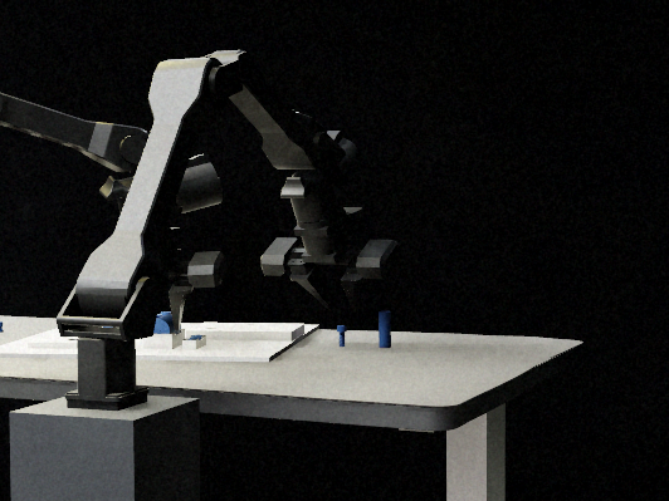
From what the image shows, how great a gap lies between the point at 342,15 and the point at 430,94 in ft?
0.719

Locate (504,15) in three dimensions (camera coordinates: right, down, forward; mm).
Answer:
(286, -395, 2302)

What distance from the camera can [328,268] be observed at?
245.4 cm

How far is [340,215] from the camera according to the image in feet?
5.867

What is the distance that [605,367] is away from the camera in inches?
89.31

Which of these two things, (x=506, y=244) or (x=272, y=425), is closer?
(x=506, y=244)

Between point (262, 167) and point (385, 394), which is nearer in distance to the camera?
point (385, 394)

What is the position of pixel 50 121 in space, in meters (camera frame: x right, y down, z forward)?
(-0.349, -0.159, 1.679)

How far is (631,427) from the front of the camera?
2.256 meters

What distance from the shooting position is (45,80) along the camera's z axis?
2675 mm

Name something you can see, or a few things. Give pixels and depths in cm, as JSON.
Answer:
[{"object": "blue peg", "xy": [385, 328], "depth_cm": 183.3}, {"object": "white task board", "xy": [252, 349], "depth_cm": 177.4}]

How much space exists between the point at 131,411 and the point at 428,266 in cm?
109.5

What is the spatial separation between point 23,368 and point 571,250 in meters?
1.006

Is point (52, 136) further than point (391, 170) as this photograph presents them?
No

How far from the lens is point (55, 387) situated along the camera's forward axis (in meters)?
1.562

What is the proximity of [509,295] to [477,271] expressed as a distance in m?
0.070

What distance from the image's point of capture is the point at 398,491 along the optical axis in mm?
2424

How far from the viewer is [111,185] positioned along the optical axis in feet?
5.618
